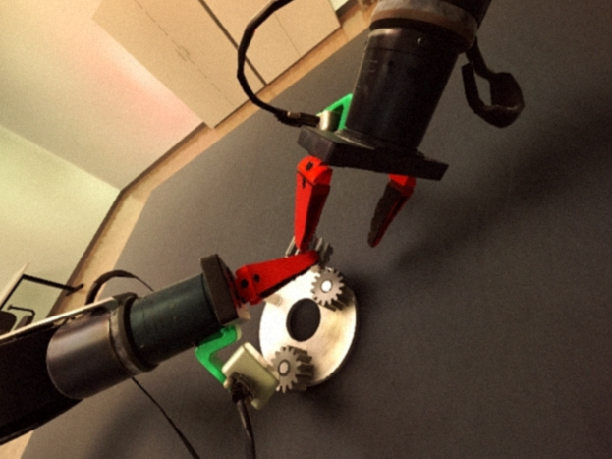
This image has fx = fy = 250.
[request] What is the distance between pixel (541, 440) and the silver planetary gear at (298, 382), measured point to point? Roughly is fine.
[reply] 18 centimeters
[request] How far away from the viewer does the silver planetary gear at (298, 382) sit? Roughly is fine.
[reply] 23 centimeters
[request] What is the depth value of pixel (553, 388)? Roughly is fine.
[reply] 16 centimeters
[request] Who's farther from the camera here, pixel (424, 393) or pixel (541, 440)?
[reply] pixel (424, 393)
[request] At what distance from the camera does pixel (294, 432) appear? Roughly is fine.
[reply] 24 centimeters
